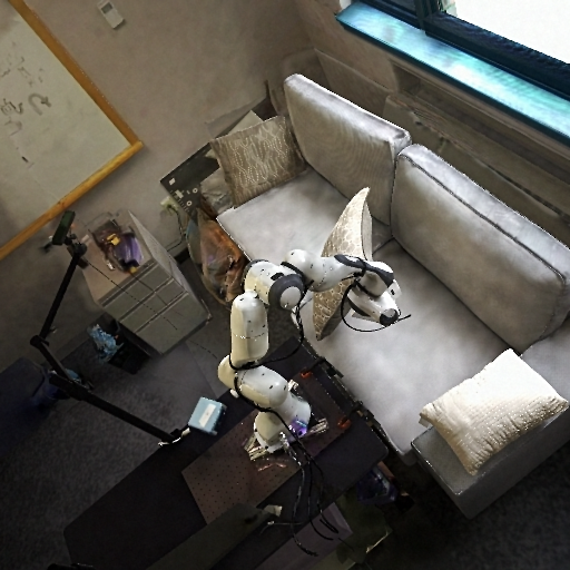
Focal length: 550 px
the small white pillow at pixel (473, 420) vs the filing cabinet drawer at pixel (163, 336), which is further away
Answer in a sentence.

In terms of distance to the camera, between the small white pillow at pixel (473, 420) and the filing cabinet drawer at pixel (163, 336) the larger belongs to the filing cabinet drawer.

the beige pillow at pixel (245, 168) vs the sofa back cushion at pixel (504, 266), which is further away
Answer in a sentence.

In terms of distance to the camera, between the beige pillow at pixel (245, 168) and the sofa back cushion at pixel (504, 266) the larger belongs to the beige pillow.

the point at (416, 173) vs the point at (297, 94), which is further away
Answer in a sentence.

In terms of distance to the camera, between the point at (416, 173) and the point at (297, 94) the larger belongs to the point at (297, 94).

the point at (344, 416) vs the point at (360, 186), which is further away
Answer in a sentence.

In terms of distance to the camera, between the point at (344, 416) and the point at (360, 186) the larger belongs to the point at (360, 186).

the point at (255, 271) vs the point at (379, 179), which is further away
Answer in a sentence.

In terms of distance to the camera, between the point at (255, 271) and the point at (379, 179) the larger belongs to the point at (379, 179).

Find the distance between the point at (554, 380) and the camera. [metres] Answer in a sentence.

The distance between the lens and the point at (554, 380) is 1.98 m.

